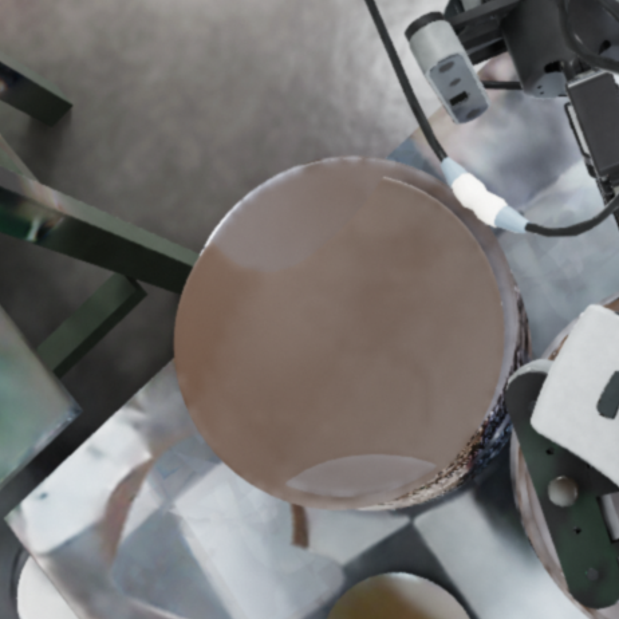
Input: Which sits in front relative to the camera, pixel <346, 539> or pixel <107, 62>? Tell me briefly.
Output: Depth-wise, of pixel <346, 539> and pixel <107, 62>, the nearer is pixel <346, 539>.
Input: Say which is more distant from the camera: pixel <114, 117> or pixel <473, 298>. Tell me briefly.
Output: From the camera's viewpoint, the farther of pixel <114, 117> and pixel <473, 298> is pixel <114, 117>.
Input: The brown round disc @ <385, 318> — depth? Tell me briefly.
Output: The depth of the brown round disc @ <385, 318> is 84 centimeters.
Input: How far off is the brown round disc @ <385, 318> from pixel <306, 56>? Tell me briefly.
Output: From pixel <306, 56> to the brown round disc @ <385, 318> it is 109 centimeters.
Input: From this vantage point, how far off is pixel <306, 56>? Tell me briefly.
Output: From where the picture was taken, pixel <306, 56> is about 186 centimeters away.
